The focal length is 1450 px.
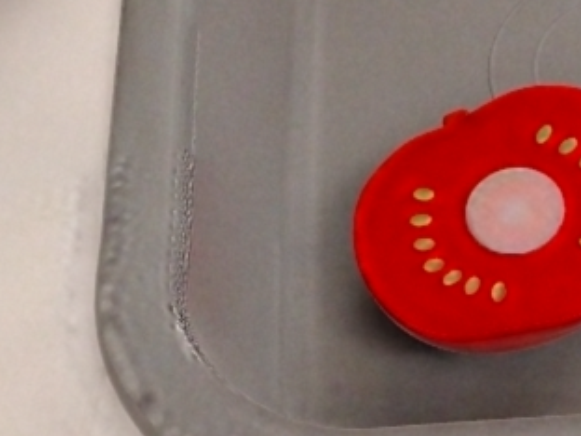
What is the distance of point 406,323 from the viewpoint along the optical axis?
0.829 feet

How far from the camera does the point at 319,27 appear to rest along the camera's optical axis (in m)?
0.323

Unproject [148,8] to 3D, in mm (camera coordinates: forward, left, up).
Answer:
(240, 23, 35)

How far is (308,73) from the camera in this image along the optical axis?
315 millimetres

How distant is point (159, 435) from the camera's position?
0.199 metres

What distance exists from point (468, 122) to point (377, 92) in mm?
45

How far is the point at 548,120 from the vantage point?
10.44 inches

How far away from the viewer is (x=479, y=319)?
0.249 meters

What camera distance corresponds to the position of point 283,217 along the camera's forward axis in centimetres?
29.1

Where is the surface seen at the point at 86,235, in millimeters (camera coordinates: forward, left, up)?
(224, 31, -3)

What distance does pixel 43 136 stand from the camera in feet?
0.773
